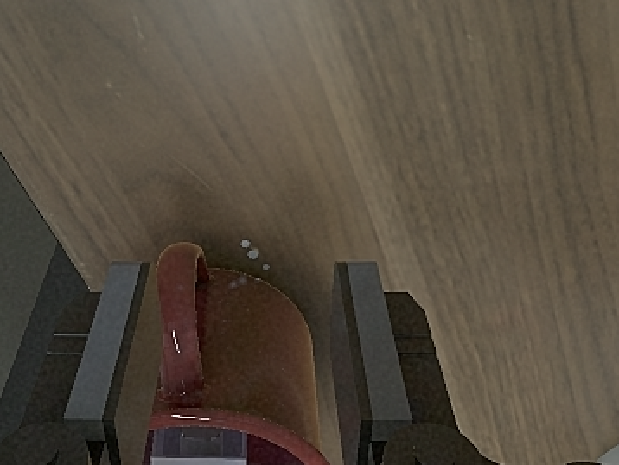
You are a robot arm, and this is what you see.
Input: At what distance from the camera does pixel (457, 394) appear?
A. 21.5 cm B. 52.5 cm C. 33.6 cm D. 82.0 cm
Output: C. 33.6 cm
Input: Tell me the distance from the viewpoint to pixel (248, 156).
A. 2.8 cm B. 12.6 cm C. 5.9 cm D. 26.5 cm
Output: D. 26.5 cm
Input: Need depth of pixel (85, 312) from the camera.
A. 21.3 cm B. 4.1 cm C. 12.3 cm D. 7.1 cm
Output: C. 12.3 cm
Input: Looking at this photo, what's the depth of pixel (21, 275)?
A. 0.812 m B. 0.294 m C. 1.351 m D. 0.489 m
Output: C. 1.351 m
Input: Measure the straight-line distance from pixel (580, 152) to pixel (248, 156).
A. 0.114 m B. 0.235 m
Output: A. 0.114 m
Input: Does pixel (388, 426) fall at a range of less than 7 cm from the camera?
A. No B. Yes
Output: A. No
